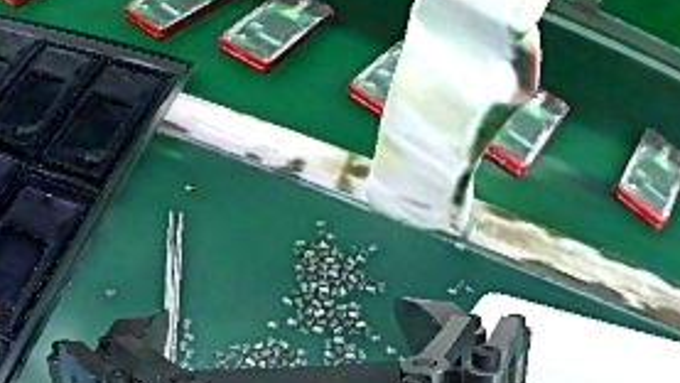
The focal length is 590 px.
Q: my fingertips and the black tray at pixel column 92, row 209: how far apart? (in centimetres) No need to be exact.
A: 24 centimetres.
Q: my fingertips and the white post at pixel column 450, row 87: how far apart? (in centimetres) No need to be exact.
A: 17 centimetres.
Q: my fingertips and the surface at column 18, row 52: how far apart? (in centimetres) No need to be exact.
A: 41 centimetres.
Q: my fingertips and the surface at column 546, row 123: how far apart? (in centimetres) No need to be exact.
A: 40 centimetres.
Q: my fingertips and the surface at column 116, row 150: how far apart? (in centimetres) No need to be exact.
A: 27 centimetres.
